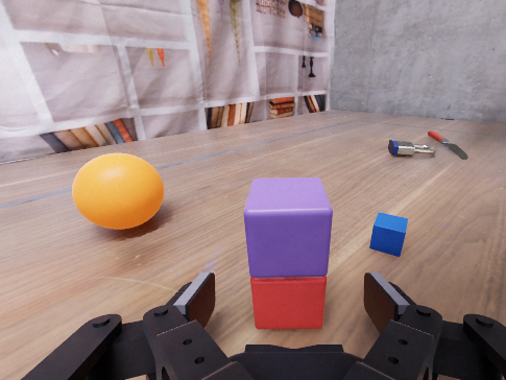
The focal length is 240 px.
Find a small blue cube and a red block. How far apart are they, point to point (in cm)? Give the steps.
Small blue cube: pixel (383, 238), depth ~ 20.2 cm
Red block: pixel (274, 293), depth ~ 13.1 cm
Difference in the image plane ~ 9.0 cm
Depth difference = 20.2 - 13.1 = 7.1 cm
Distance = sqrt(difference in the image plane**2 + depth difference**2) = sqrt(9.0**2 + 7.1**2) = 11.5 cm
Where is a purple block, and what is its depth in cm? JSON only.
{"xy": [270, 212], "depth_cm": 10.9}
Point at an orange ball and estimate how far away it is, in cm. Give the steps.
Pixel: (124, 182)
Edge pixels: (117, 153), (117, 229)
Apparent size = 229 - 153 = 76 px
Physical size ~ 7.1 cm
Distance from the camera = focal length * physical size / apparent size = 240 * 7.1 / 76 = 22.4 cm
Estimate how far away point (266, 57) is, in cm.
81.8
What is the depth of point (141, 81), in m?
0.591
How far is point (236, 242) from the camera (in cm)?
22.4
